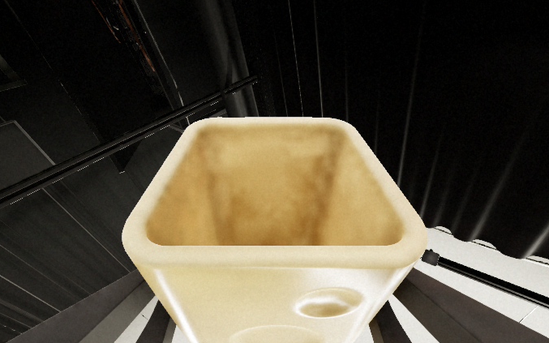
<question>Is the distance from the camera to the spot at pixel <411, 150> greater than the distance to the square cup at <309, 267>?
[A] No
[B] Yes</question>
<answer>B</answer>
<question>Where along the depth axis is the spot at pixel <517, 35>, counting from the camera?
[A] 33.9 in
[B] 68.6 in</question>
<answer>A</answer>
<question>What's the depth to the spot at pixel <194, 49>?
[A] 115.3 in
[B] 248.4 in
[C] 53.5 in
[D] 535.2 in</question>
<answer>C</answer>
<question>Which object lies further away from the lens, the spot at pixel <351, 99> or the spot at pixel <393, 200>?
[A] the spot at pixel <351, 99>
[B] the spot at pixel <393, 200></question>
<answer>A</answer>
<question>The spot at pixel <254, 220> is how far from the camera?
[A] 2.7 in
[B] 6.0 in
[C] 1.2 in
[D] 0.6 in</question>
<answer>B</answer>
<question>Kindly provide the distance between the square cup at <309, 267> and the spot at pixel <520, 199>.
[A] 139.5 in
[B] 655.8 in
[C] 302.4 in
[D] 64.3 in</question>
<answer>D</answer>
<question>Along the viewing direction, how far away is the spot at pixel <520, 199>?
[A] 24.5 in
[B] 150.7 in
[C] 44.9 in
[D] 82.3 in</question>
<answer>C</answer>
